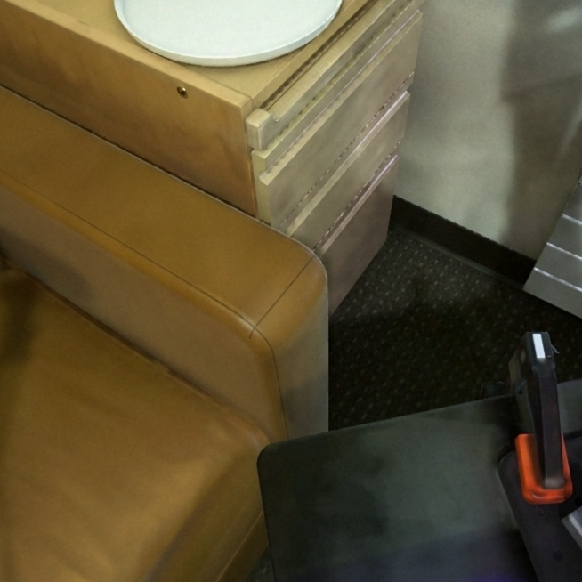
The picture puts the cabinet drawer at pixel (371, 146) at a depth of 919 millimeters.
From the lens, the white plate at pixel (222, 25) is about 658 millimeters away.
Relative to the camera, the spot at (404, 581) sits at a depth of 361 millimeters.
The distance from the camera to the spot at (368, 269) comes out to 1347 millimeters.
The Euclidean distance from the white plate at pixel (222, 25) to the cabinet drawer at pixel (371, 146) measures 336 millimeters.
